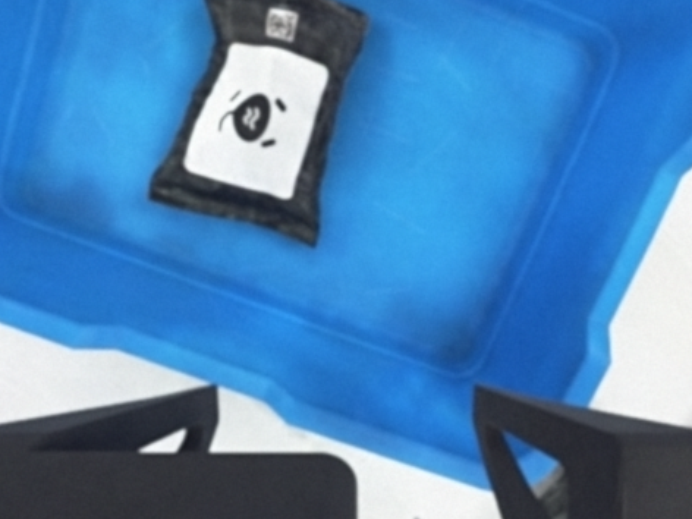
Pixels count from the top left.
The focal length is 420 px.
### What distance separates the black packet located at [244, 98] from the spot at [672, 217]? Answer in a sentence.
distance from the black packet located at [244, 98] to the spot at [672, 217] is roughly 24.1 cm

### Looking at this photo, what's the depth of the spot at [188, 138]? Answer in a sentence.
The distance from the camera to the spot at [188, 138] is 20.1 cm.

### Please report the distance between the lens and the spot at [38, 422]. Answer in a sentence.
The camera sees the spot at [38, 422] at a depth of 8.2 cm.

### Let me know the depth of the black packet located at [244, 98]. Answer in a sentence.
The distance between the camera and the black packet located at [244, 98] comes out to 19.6 cm.

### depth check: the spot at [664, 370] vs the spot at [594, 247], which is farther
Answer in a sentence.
Of the spot at [664, 370] and the spot at [594, 247], the one farther from the camera is the spot at [664, 370].

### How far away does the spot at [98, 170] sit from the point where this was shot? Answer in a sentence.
The spot at [98, 170] sits 23.4 cm from the camera.

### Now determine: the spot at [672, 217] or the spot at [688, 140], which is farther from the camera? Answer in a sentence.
Of the spot at [672, 217] and the spot at [688, 140], the one with the larger depth is the spot at [672, 217].

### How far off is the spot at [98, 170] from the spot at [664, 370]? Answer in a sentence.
Taking depth into account, the spot at [664, 370] and the spot at [98, 170] are 34.7 cm apart.

